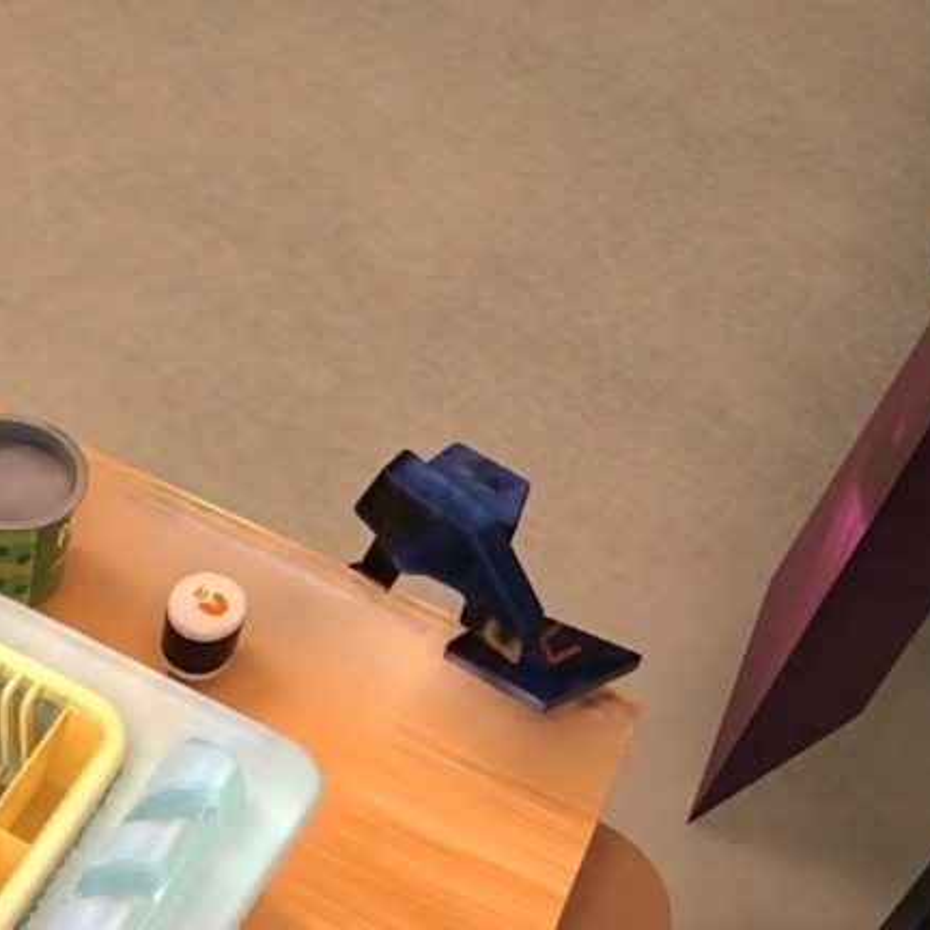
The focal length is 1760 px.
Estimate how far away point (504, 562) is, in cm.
72.9
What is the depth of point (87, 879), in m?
0.550
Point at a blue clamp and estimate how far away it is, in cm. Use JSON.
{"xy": [453, 524], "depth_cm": 72.6}
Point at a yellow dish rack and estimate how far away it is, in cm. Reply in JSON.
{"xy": [82, 776], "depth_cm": 58.0}
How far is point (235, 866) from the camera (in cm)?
57.5
